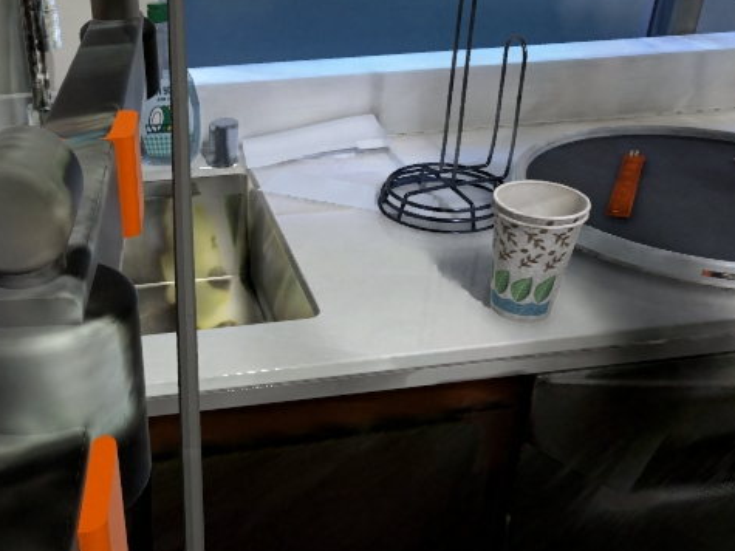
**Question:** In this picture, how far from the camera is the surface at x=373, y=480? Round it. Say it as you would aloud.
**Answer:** Ninety centimetres.

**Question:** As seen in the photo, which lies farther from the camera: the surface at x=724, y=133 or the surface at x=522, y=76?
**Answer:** The surface at x=724, y=133.

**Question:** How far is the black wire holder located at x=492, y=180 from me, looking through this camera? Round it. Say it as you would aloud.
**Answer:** One hundred ten centimetres.

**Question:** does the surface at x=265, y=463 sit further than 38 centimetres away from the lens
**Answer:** Yes.

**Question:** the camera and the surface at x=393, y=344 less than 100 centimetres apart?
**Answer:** Yes.

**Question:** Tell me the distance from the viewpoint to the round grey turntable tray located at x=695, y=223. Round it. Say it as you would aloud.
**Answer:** One hundred six centimetres.

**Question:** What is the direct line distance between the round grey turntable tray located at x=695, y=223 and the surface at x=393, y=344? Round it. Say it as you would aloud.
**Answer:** Forty-four centimetres.

